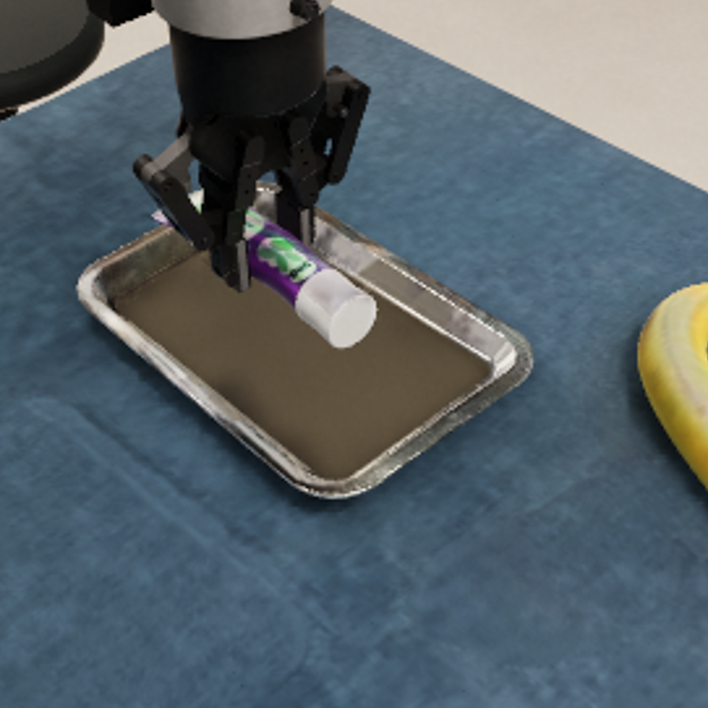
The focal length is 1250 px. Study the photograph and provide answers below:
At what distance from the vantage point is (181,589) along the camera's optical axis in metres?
0.642

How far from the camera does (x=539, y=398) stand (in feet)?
2.431

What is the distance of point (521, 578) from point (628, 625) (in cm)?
5.4

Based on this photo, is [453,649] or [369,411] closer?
[453,649]

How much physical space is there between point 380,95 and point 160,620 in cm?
49.7

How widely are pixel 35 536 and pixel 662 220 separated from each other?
46.4 centimetres

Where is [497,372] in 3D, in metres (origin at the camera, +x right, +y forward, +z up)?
(0.083, 0.750, -0.010)

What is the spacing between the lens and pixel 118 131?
941 millimetres

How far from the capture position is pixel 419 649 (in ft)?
2.037

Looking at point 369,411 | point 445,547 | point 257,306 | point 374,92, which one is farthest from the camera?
point 374,92

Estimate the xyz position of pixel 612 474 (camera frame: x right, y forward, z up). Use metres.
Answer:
(0.137, 0.701, -0.063)

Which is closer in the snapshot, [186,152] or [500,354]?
[186,152]

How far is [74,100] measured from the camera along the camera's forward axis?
3.195 feet

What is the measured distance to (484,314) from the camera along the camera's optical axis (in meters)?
0.769

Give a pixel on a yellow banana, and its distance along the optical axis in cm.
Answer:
[677,364], 71.0 cm

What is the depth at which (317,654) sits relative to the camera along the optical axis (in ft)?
2.025

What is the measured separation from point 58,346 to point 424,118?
0.347 meters

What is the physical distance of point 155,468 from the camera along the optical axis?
0.699m
